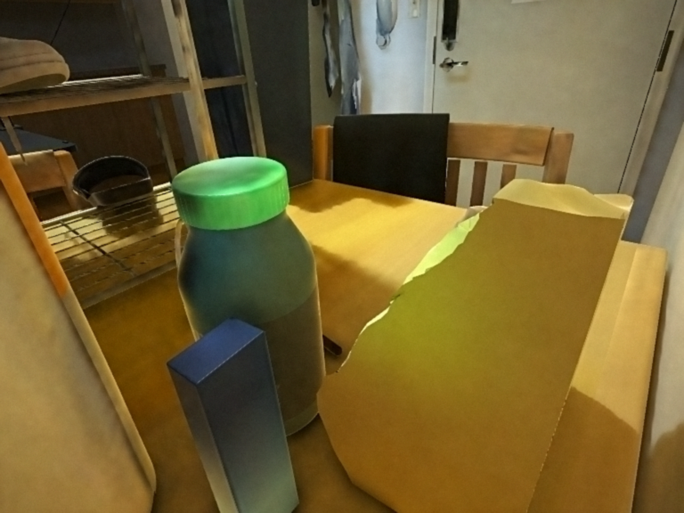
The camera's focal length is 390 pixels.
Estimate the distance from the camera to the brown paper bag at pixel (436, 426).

approx. 18.0 cm

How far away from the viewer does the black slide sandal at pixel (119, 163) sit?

approx. 73.9 cm

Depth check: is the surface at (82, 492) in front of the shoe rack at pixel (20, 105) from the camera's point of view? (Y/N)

Y

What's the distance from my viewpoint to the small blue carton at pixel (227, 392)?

approx. 17.5 cm

